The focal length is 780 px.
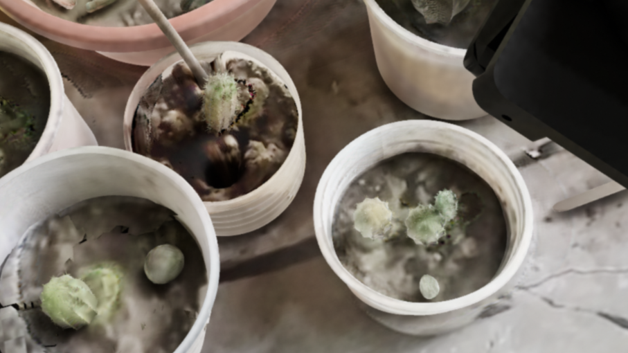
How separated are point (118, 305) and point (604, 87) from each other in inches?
9.16

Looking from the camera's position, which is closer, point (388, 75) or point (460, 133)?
point (460, 133)

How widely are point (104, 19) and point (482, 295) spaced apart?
235 millimetres

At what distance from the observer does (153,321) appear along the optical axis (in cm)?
32.9

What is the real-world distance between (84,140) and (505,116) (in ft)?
0.903

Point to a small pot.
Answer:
[228, 114]

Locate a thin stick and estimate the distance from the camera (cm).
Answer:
(194, 67), 37.4 cm

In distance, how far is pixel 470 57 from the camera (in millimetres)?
191

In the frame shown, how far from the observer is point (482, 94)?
6.60 inches

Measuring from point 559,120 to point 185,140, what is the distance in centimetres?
24.1

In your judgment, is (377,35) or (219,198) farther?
(377,35)

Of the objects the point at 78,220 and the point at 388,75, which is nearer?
the point at 78,220

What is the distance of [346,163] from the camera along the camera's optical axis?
1.202 feet

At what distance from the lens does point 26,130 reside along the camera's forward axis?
0.370 meters

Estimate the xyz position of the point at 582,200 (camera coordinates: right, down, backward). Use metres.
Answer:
(0.138, 0.012, -0.400)

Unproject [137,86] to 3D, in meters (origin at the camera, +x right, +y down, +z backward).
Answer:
(-0.084, -0.043, -0.372)

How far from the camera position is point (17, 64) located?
1.256 feet

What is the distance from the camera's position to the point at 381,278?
35.4 cm

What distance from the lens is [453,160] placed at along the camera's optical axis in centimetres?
37.9
